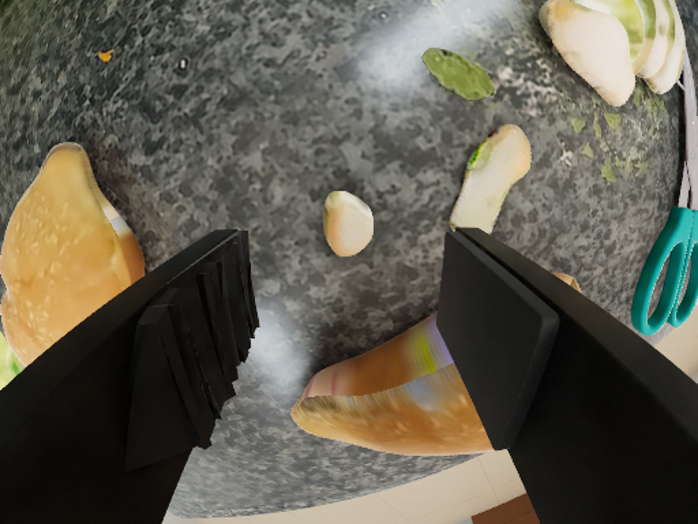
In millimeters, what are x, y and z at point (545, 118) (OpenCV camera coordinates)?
(95, -70, 124)

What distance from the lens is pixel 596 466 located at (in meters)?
0.02

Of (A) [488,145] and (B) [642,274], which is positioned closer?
(A) [488,145]

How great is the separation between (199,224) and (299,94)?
2.95 inches

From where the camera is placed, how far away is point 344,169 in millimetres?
133

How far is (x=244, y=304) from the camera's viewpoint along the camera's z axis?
0.239ft

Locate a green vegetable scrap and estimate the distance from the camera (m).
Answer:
[454, 67], 0.116 m

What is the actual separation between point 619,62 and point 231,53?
18.6cm

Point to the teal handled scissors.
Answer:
[685,243]

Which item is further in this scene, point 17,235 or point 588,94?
point 588,94

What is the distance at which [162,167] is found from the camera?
5.12 inches

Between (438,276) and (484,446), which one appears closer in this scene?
(484,446)

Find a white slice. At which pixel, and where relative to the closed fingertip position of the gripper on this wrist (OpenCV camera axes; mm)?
(574, 25), offset (104, -113, 9)

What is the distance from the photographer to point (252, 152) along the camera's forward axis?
0.13 meters

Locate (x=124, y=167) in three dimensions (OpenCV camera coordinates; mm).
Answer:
(-113, -48, 129)

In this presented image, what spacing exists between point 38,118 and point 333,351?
9.03 inches

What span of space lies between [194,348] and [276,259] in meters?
0.10

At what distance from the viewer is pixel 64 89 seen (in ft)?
0.36

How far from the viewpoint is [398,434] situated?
0.370ft

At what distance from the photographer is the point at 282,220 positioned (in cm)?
14.0
